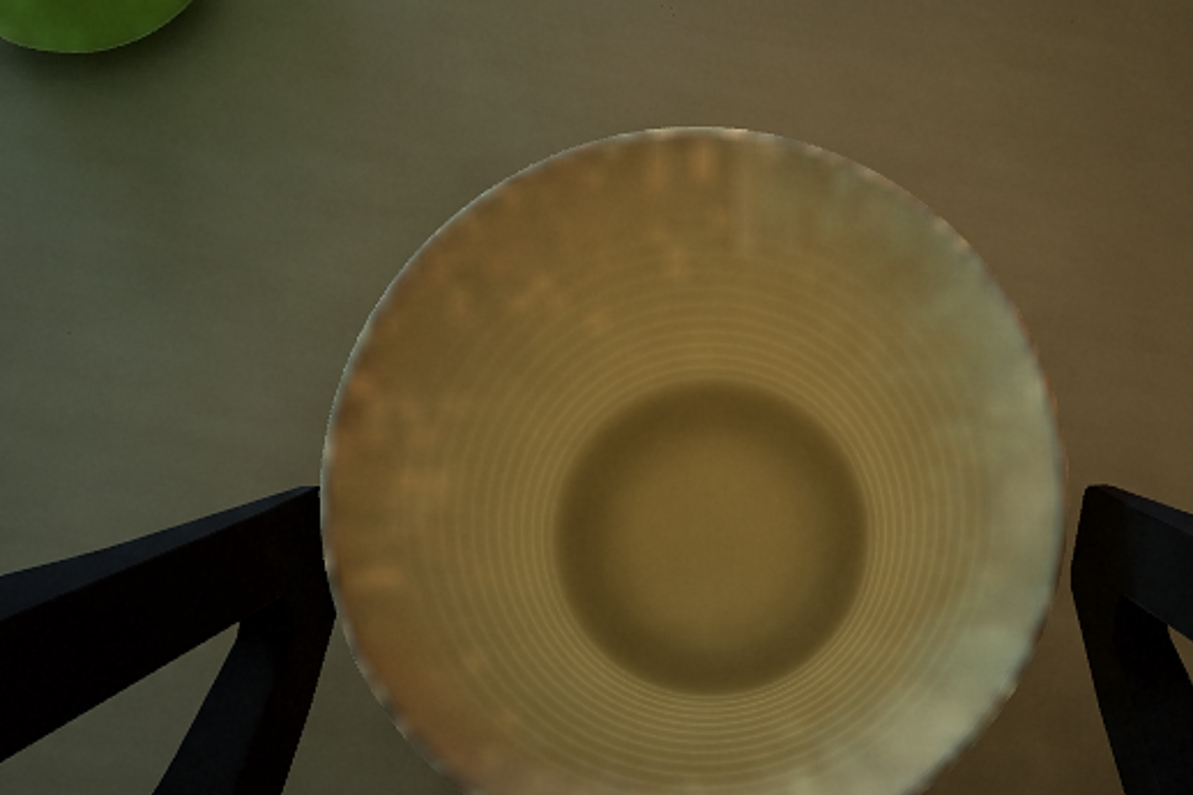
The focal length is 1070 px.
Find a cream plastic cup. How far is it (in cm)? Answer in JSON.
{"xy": [731, 448], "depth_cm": 19.5}
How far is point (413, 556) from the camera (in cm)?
12.6
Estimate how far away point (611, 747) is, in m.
0.134
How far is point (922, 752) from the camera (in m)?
0.109
